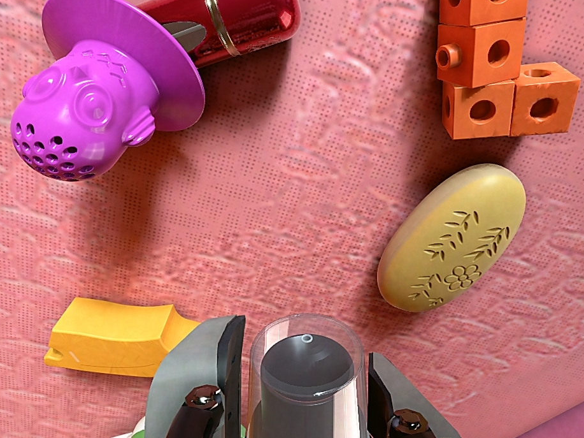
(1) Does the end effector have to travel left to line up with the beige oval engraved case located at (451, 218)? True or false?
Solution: false
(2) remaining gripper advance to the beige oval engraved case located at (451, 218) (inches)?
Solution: 0.3 in
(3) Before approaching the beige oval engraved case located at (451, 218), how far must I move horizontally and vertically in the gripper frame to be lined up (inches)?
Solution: right: 2.3 in, up: 2.2 in
